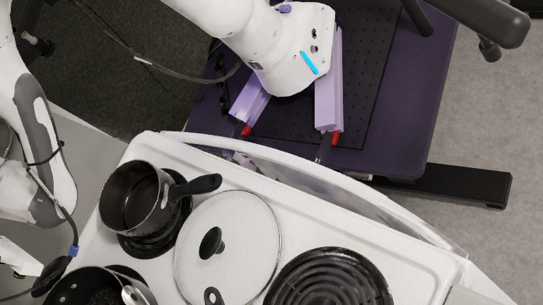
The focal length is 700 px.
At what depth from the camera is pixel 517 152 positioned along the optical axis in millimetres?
2023

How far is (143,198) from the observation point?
55.11 inches

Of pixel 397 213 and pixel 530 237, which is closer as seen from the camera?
pixel 397 213

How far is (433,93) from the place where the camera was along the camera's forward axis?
1.375 m

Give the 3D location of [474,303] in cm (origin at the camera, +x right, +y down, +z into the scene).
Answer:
(29.4, 22.0, 101.5)

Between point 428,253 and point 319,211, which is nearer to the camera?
point 428,253

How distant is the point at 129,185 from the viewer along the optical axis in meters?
1.414

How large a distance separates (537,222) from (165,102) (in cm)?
151.0

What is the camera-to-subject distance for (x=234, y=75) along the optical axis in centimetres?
164.7

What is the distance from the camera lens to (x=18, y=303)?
1483 millimetres

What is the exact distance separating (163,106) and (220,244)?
165.6cm

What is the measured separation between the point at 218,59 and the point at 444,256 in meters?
0.825

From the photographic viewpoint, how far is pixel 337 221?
1.178 m

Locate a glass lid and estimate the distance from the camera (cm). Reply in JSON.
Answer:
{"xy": [248, 243], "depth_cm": 122.3}

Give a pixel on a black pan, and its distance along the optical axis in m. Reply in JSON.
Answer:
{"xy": [142, 215], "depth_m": 1.383}

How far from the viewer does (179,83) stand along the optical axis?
280.9cm

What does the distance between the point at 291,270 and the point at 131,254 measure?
362mm

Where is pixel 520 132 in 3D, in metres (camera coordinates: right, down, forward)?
(0.726, -0.059, 2.041)
